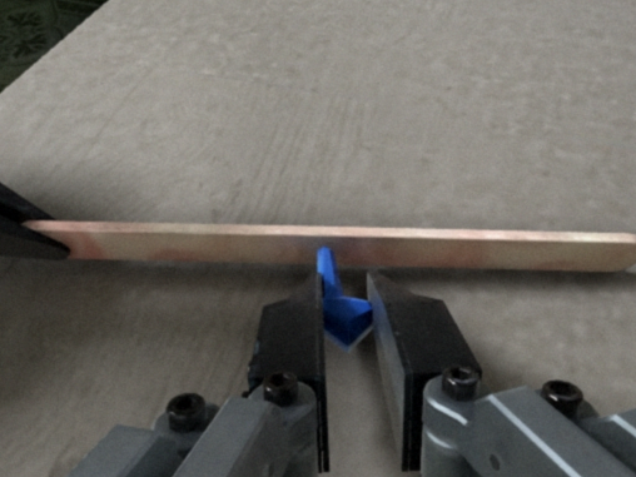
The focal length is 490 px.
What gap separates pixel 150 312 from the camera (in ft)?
0.481

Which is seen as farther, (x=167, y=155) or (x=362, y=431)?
(x=167, y=155)

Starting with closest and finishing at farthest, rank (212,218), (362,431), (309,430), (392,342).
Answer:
(309,430), (392,342), (362,431), (212,218)

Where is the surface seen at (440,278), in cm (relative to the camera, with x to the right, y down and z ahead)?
(3.7, 1.3, 15.0)

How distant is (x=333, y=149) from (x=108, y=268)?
0.294 ft

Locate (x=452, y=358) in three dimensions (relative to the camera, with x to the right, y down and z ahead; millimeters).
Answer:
(22, 20, 81)

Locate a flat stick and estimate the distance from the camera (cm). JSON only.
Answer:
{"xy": [155, 234], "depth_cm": 14.2}

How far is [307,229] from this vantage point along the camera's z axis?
140mm

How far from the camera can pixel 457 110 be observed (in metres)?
0.198

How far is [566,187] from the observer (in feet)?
0.563

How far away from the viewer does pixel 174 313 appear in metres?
0.146

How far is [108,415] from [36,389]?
2.3 cm

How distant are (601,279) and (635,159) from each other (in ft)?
0.191

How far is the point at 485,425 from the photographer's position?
0.059 metres

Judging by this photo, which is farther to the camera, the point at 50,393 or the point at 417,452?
the point at 50,393

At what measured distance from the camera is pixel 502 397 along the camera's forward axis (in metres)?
0.058

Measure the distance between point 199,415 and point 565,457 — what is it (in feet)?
0.143

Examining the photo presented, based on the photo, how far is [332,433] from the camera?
12.3cm
